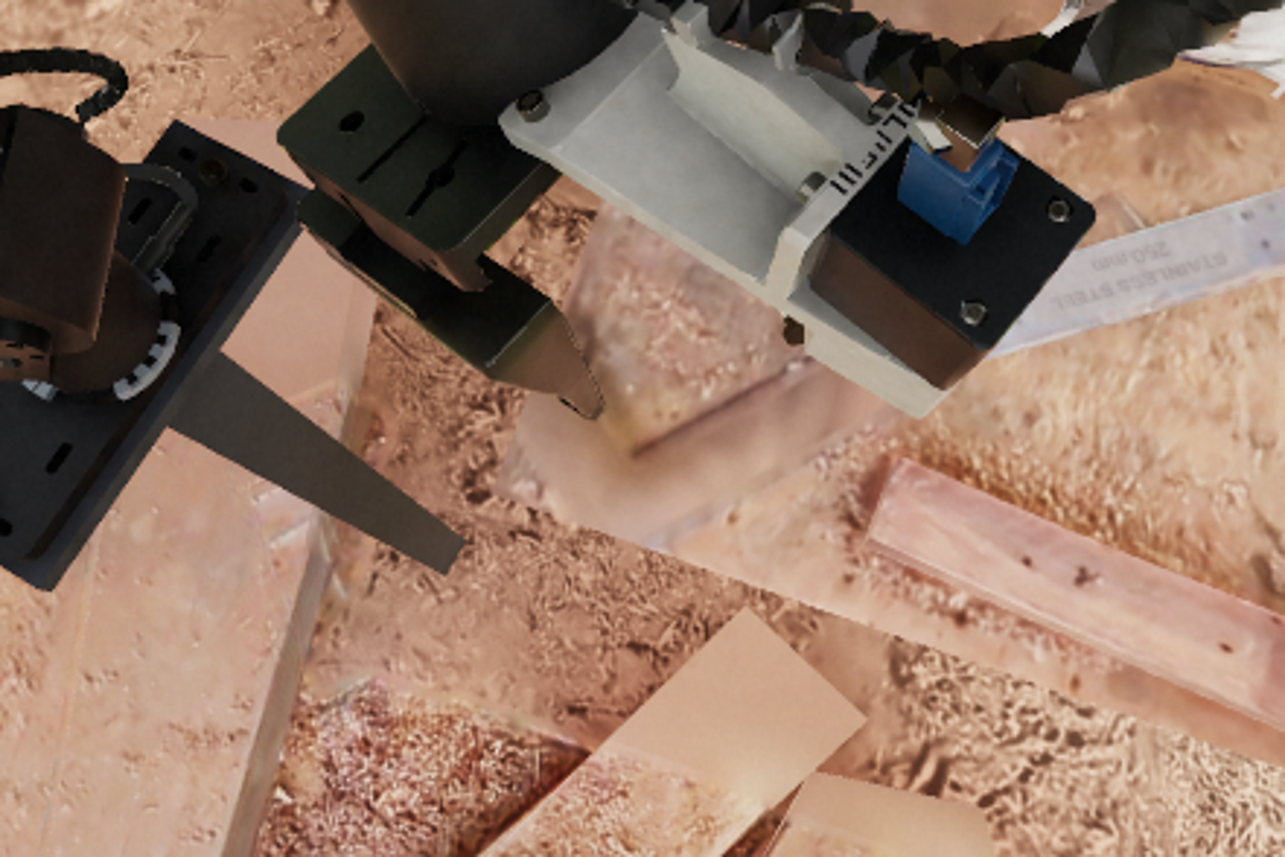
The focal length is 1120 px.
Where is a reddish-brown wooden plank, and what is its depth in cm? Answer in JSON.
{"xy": [1184, 628], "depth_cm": 45.1}
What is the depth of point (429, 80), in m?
0.204
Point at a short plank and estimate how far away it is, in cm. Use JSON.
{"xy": [715, 773], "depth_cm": 111.8}
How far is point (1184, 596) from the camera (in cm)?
45.5
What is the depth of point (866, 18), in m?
0.161
